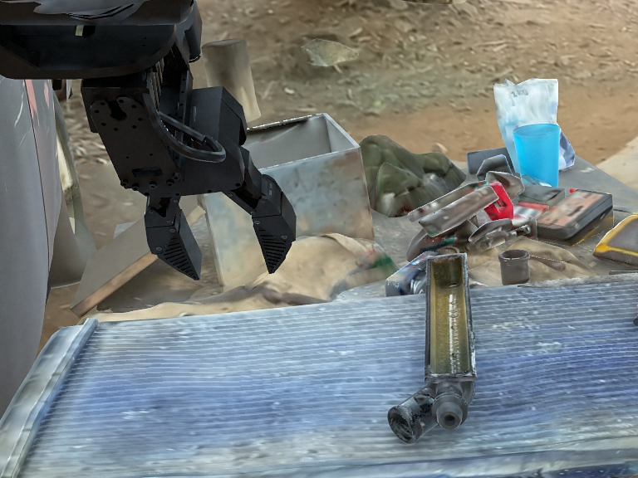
[INFO] pixel 520,89 z-depth: 166.0 centimetres
[INFO] camera depth of the flat rectangular case near 593,215: 135.4 centimetres
[INFO] distance camera to the curved metal strip near 478,233: 129.4 centimetres
[INFO] range to the socket near 512,265: 120.7 centimetres
[INFO] deeper of the long narrow channel near 453,298 and the brown wooden board near 130,258: The brown wooden board
[INFO] proximity winner pixel 359,207 vs pixel 261,446: Pixel 261,446
[INFO] pixel 86,343 camera distance: 110.6 centimetres
